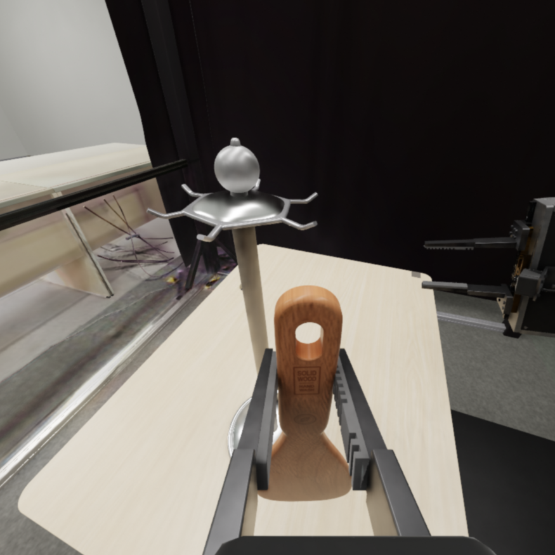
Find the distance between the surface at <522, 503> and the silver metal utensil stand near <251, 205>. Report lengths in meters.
Around 1.03 m.

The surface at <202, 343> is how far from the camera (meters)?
Around 0.59 m.

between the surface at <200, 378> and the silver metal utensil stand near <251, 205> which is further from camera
The surface at <200, 378>.

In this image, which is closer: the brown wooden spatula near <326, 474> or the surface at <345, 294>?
The brown wooden spatula near <326, 474>.

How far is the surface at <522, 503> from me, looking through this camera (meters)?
Around 0.62 m.

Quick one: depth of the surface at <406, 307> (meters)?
Around 0.65 m.

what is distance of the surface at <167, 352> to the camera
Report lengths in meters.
Around 0.57 m.

